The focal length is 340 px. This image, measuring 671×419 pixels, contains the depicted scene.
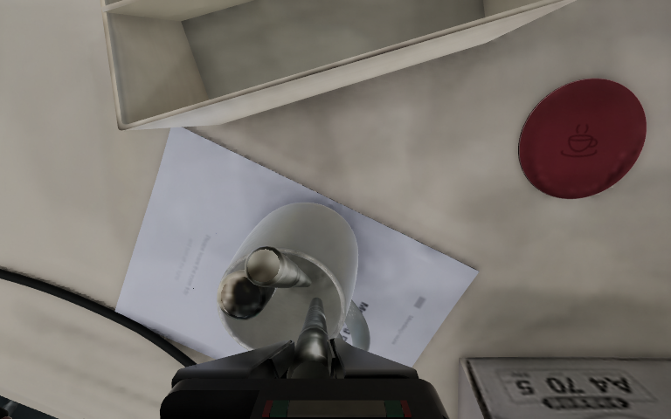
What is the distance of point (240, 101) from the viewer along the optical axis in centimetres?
17.6

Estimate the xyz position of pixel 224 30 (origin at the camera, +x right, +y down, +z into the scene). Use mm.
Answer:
(-84, -136, 258)

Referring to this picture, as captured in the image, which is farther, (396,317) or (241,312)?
(396,317)

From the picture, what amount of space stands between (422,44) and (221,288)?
0.162 metres

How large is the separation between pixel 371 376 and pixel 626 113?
0.937 feet

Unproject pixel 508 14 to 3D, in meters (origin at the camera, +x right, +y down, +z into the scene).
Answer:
(0.071, -0.080, 0.138)

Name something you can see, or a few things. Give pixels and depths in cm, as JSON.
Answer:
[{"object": "red round coaster", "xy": [584, 161], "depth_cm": 26.3}]

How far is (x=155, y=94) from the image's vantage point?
20.2 cm

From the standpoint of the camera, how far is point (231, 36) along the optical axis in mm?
259

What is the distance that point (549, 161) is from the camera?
0.266 meters

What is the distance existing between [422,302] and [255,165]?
19.4cm

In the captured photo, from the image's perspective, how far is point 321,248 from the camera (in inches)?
8.26

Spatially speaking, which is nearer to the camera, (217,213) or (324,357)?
(324,357)

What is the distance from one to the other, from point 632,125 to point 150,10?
13.32 inches

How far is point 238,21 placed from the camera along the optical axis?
255 mm

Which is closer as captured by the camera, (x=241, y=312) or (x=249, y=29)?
(x=241, y=312)

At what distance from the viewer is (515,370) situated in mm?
306

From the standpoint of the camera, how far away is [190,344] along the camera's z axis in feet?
1.149
